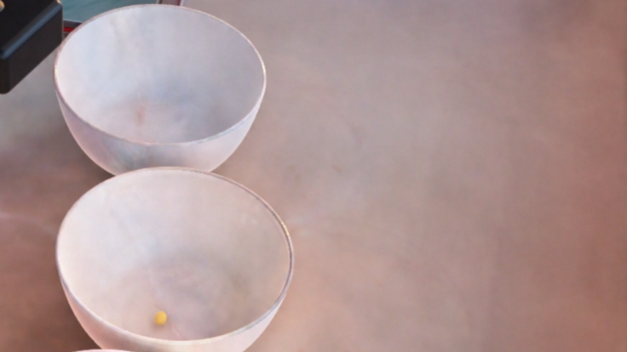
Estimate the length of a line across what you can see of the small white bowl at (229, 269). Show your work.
Real span ≈ 11.8 cm
Edges: (57, 231), (283, 298)
Span in pixels = √((283 − 57)² + (298 − 231)²) = 236 px
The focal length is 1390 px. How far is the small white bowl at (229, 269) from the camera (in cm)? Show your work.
Depth = focal length × real span / span in pixels = 1390 × 11.8 / 236 = 69.5 cm
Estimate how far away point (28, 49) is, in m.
0.537
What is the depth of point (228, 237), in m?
0.741
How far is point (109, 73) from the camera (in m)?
0.823
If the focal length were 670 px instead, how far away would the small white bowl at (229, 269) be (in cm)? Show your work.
Depth = focal length × real span / span in pixels = 670 × 11.8 / 236 = 33.5 cm
